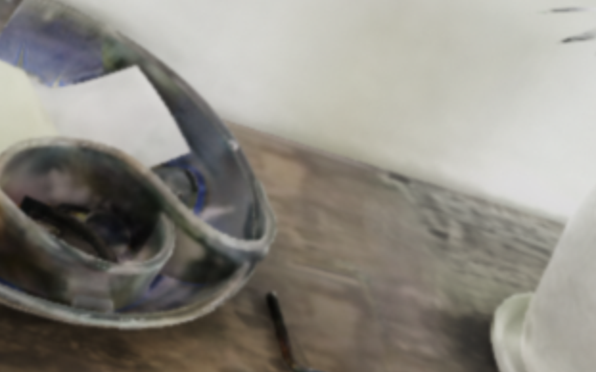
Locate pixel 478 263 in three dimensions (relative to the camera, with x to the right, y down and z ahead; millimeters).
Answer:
(128, 55, 960)

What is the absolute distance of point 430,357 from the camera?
83.4cm

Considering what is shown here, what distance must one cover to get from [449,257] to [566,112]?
0.17 metres

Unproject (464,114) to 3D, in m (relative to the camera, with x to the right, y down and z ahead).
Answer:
(0.125, -0.054, 1.009)

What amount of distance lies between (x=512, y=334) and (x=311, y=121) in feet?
0.70

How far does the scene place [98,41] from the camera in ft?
2.78

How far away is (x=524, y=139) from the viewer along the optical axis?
1038 millimetres

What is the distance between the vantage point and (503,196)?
3.517 ft

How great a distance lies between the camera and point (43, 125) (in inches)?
30.85

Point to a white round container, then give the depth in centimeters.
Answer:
[503,325], 89.0 centimeters

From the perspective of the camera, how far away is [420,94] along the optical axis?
0.99 m

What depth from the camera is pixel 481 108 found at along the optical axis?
3.311ft

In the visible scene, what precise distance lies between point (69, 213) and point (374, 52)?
0.29 m

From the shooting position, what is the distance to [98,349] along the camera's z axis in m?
0.68
